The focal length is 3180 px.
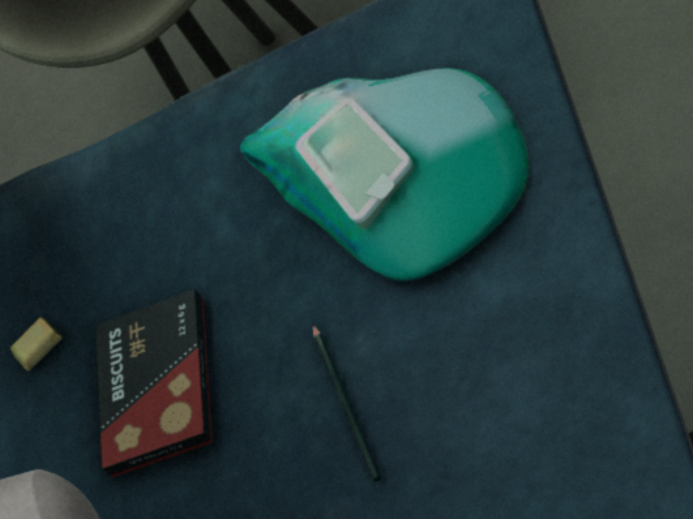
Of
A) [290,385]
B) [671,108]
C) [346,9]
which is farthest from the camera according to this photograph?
[346,9]

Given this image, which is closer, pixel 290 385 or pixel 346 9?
pixel 290 385

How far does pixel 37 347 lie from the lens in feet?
9.04

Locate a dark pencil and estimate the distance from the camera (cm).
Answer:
(367, 450), 256.1 cm

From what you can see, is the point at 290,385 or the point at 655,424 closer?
the point at 655,424

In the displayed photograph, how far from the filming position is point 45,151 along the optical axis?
3.93 m

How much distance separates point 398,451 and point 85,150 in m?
0.50

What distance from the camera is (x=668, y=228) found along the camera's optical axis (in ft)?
11.37

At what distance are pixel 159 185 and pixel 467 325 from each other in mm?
367

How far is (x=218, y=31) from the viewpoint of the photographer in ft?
12.83

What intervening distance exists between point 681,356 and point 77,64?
711 millimetres

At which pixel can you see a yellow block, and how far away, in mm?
[41, 346], 2757 mm

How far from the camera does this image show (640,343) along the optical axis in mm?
2511

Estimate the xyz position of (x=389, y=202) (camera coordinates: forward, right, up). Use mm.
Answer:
(2658, 36, 47)

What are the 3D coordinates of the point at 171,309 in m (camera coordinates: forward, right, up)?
(2.713, -0.149, -0.043)

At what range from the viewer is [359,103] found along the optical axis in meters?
2.72

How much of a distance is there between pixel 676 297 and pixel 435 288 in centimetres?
83.6

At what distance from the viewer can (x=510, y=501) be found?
2485 millimetres

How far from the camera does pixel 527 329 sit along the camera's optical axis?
8.416ft
